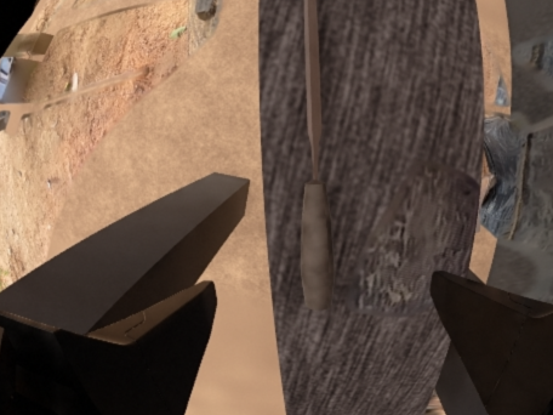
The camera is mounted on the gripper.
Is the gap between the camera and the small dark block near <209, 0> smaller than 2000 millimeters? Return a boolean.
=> True
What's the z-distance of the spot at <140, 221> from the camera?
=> Around 501 millimeters.
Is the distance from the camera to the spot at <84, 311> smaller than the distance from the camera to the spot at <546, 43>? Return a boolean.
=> True
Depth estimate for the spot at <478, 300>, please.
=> Around 69 millimeters.
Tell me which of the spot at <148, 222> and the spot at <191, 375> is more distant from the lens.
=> The spot at <148, 222>.
